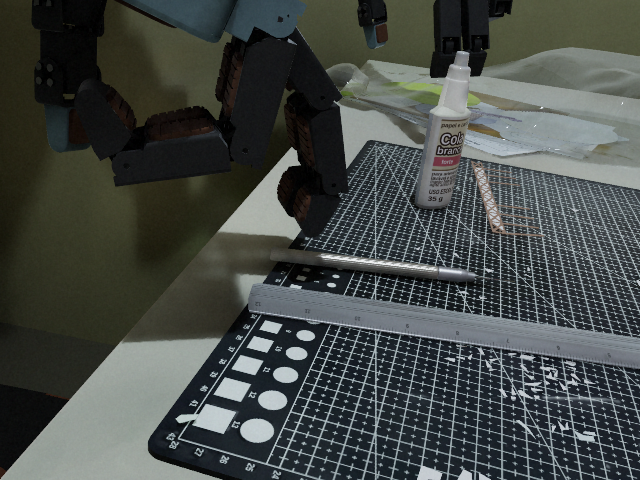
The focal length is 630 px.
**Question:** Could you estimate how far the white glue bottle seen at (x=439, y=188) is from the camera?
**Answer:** 464 mm

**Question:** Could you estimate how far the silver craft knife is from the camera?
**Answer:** 367 mm

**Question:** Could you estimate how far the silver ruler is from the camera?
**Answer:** 320 mm

